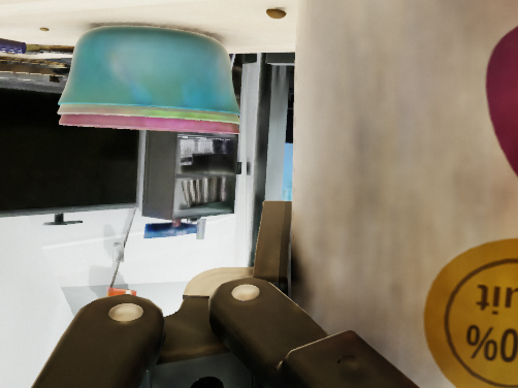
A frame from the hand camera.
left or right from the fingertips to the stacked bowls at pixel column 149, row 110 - left
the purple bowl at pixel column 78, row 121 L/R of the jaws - left
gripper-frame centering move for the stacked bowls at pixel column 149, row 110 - 129 mm to the left; 43 mm down
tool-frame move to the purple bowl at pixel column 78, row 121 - 174 mm to the left; 51 mm down; 251 mm forward
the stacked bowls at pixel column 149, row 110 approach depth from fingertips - 245 mm
